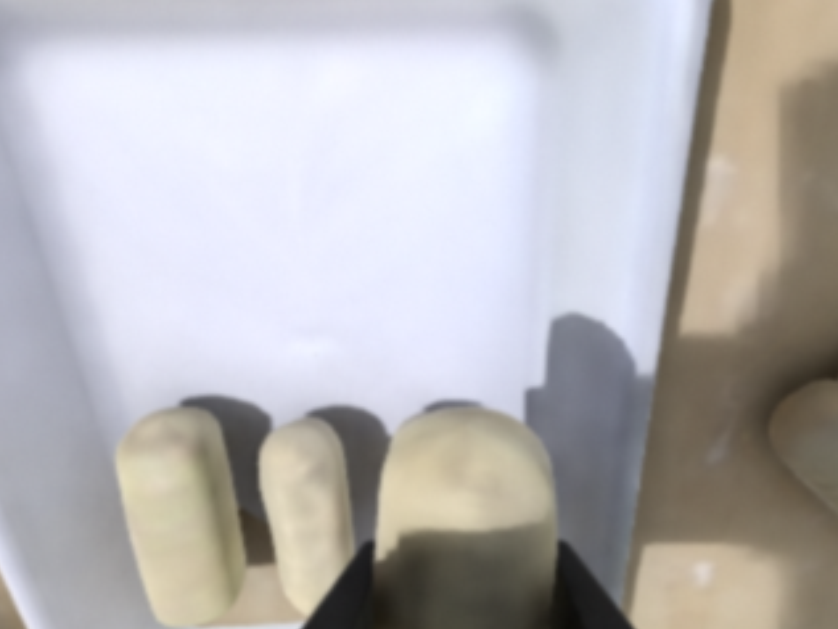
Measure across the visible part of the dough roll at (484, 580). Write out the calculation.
True size ≈ 2.6 cm
Opposite edges: (373, 580), (554, 580)
Size in pixels = 554 - 373 = 181 px
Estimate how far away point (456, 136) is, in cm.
12.9
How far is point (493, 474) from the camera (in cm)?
7.0
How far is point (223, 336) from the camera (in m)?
0.15
